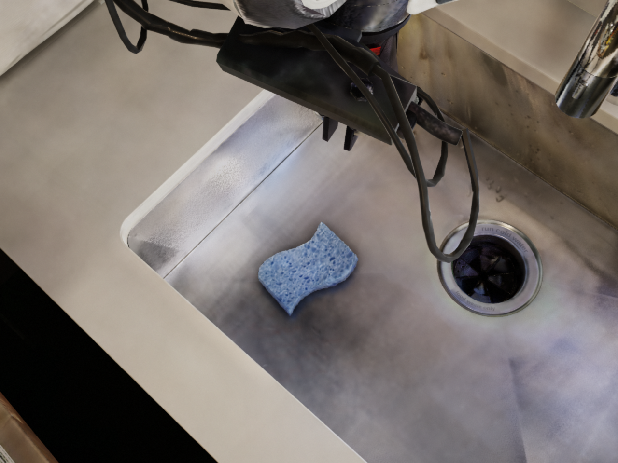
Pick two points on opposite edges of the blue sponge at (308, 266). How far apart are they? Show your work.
Real span ≈ 10.6 cm
Endpoints: (270, 293), (344, 243)
Apparent span = √((344 - 270)² + (293 - 243)²) = 89 px
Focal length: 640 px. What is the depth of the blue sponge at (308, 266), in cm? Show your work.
Depth = focal length · real span / apparent span = 640 · 10.6 / 89 = 76.2 cm
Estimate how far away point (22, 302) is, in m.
1.503
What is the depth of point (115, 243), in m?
0.612
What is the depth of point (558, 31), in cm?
69.1
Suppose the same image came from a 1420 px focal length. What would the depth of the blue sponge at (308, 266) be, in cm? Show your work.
Depth = focal length · real span / apparent span = 1420 · 10.6 / 89 = 169.1 cm
